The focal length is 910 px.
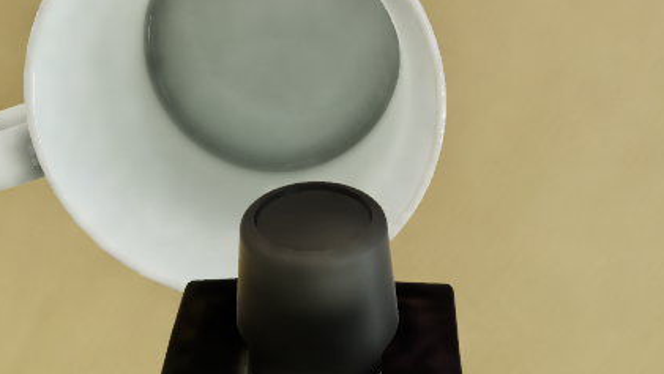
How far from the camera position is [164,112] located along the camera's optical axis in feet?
0.93

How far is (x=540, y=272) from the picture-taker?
307 millimetres

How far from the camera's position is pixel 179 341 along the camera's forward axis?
8.0 cm

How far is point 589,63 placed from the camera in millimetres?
285

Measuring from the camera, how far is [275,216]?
78mm

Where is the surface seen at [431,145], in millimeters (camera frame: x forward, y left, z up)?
(200, -22, 9)

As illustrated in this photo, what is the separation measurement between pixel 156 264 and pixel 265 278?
14.5cm

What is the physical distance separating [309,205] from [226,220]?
0.538 feet

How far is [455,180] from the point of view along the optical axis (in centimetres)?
29.8

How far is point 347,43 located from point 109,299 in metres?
0.12

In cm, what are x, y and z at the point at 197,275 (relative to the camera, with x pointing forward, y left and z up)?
(21.5, 3.2, -2.1)

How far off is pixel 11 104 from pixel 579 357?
0.21 meters

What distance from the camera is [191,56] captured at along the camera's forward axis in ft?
0.93

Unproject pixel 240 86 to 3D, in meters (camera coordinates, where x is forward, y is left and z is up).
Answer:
(0.285, 0.028, 0.032)

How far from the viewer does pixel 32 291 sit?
317 millimetres

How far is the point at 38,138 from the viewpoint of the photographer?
20.3 cm

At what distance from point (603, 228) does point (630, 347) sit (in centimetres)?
4.7

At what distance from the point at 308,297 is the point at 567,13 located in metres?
0.23
